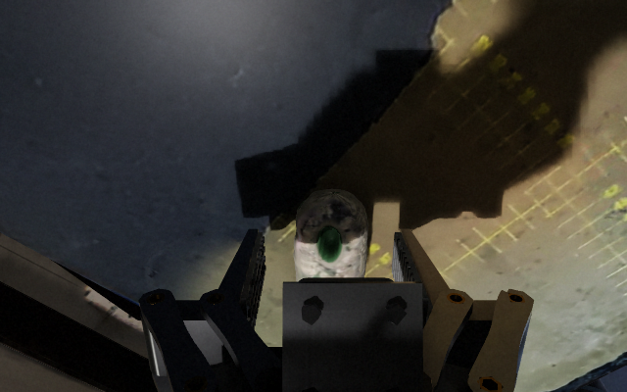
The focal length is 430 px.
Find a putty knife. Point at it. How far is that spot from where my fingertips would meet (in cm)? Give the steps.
Where the fingertips would meet: pixel (328, 247), depth ~ 21.1 cm
Putty knife: pixel (315, 255), depth ~ 21.3 cm
Forward = object depth - fingertip depth = 21.3 - 21.1 = 0.2 cm
Right of the fingertips ~ -0.6 cm
Down from the fingertips ~ 0.4 cm
Straight-line distance = sqrt(forward**2 + right**2 + down**2) = sqrt(0.2**2 + (-0.6)**2 + 0.4**2) = 0.7 cm
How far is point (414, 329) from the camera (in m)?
0.083
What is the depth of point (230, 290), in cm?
15.7
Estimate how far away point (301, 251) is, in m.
0.215
